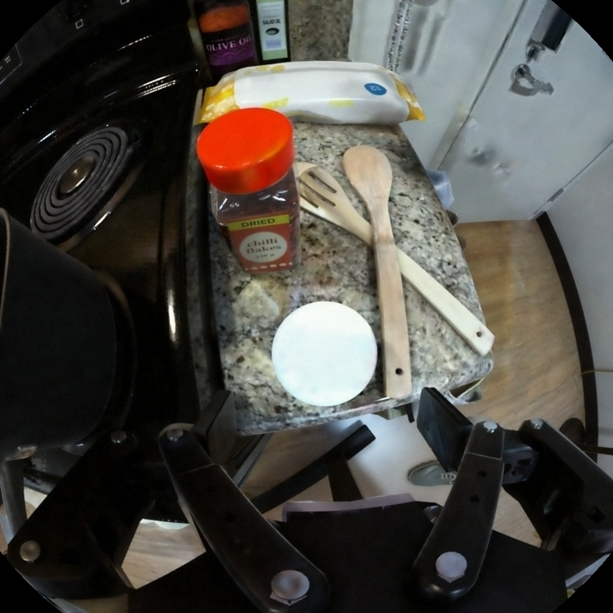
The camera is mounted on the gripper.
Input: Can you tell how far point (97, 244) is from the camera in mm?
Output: 213 millimetres.
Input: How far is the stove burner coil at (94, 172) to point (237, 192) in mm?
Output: 255 millimetres.
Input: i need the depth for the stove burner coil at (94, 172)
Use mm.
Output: 227 millimetres.
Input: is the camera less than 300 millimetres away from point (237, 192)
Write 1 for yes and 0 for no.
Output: 1
